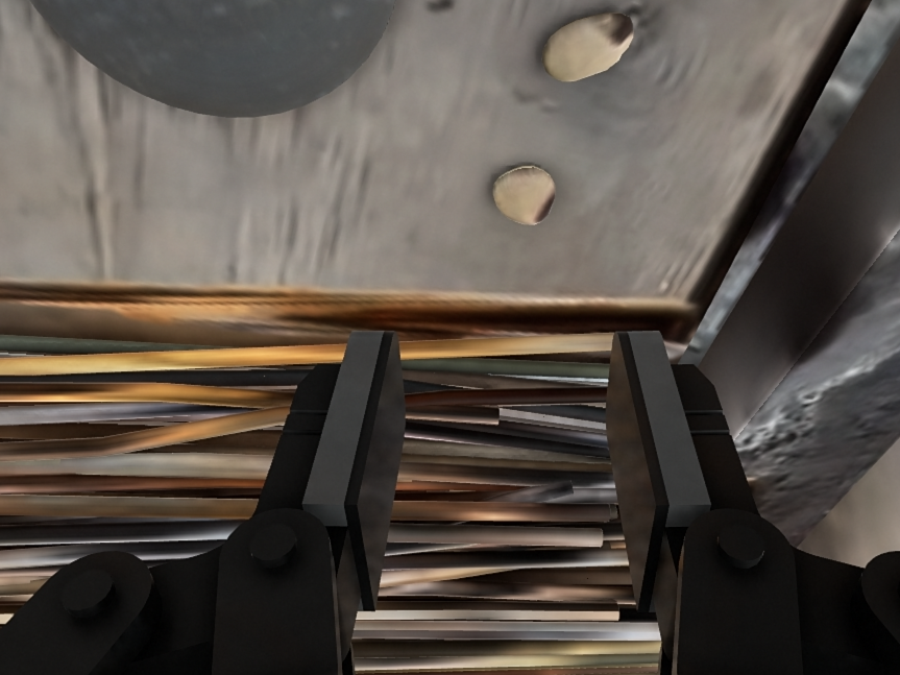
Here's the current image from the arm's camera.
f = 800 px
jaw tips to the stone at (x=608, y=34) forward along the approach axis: 4.6 in
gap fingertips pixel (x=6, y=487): 8.1 in
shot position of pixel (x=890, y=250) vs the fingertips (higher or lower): higher
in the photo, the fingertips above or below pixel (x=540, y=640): above
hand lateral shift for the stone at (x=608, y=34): 1.1 in right
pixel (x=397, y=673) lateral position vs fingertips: 1.6 in left
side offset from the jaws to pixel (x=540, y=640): 0.5 in right
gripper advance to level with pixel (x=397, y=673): 2.9 in
